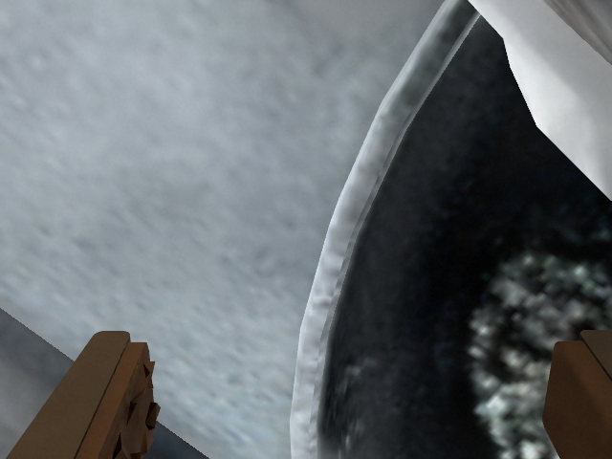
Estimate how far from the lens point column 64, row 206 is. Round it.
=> Close to 4 inches.
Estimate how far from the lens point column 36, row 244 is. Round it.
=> Close to 4 inches.
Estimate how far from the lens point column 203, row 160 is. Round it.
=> Close to 4 inches.
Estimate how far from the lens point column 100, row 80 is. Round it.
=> Close to 4 inches.
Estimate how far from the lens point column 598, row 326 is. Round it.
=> Close to 4 inches.
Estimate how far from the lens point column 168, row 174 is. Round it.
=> Close to 4 inches.
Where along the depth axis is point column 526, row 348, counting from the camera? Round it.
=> About 4 inches from the camera.
